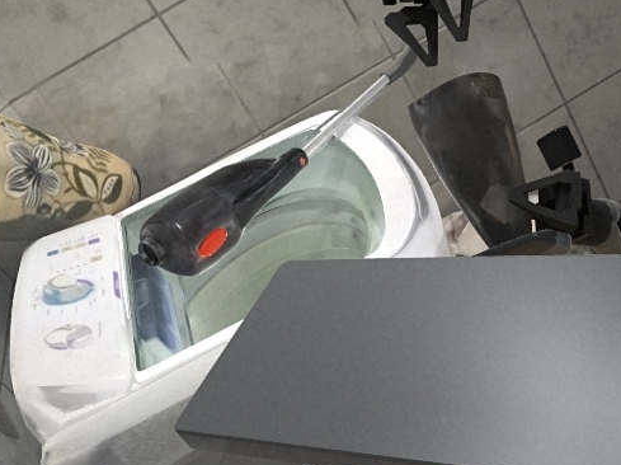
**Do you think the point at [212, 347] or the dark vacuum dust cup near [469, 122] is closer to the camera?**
the dark vacuum dust cup near [469, 122]

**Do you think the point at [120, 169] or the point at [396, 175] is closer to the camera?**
the point at [396, 175]

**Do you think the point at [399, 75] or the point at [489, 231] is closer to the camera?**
the point at [489, 231]

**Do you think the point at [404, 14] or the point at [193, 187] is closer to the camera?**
the point at [404, 14]

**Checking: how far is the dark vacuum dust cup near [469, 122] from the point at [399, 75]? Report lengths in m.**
0.8 metres

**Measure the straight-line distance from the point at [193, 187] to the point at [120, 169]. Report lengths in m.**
0.4 metres

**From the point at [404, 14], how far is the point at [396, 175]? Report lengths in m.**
0.4 metres

